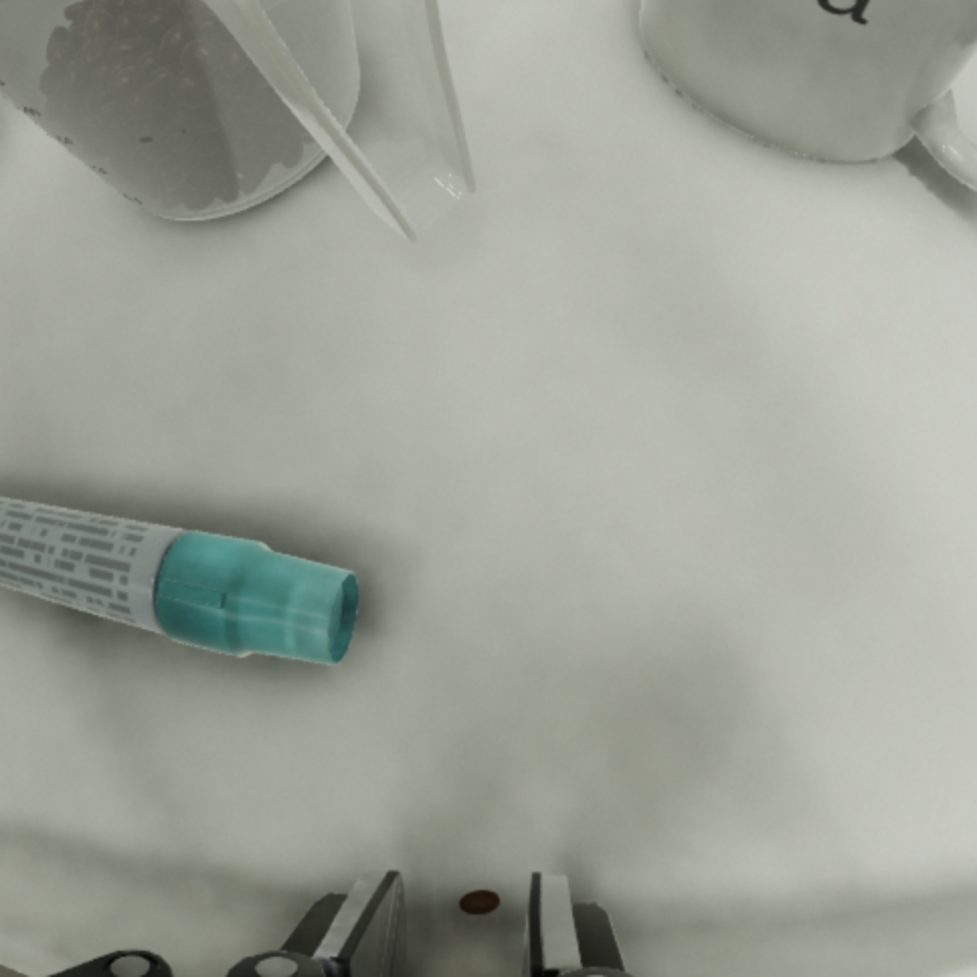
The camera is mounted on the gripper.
Input: What does the arm have to do, in the gripper's frame, to bring its fingertips to the point at [955, 272]? Round it.
Output: Right 12 centimeters, up 14 centimeters and forward 1 centimeter.
Input: Horizontal alignment with the point at [154, 828] requires moving which way, left or right?
Output: Left.
Input: Under 7 centimeters from my fingertips to the point at [221, 314]? (yes/no)
Output: No.
